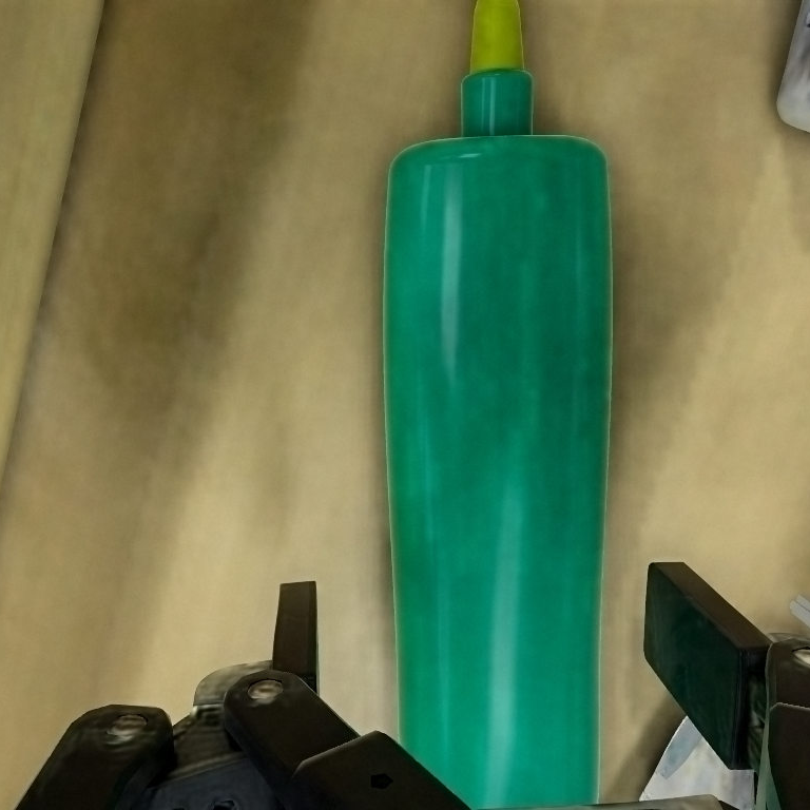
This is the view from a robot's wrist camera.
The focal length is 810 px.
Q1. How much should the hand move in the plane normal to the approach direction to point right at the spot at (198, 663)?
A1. 6.1 centimeters left; 2.6 centimeters down

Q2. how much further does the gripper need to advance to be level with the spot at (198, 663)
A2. 2.5 centimeters

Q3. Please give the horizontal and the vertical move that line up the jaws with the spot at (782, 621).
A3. 8.2 centimeters right; 1.9 centimeters down

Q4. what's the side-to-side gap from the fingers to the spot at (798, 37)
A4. 6.9 centimeters right

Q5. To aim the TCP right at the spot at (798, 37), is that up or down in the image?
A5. up

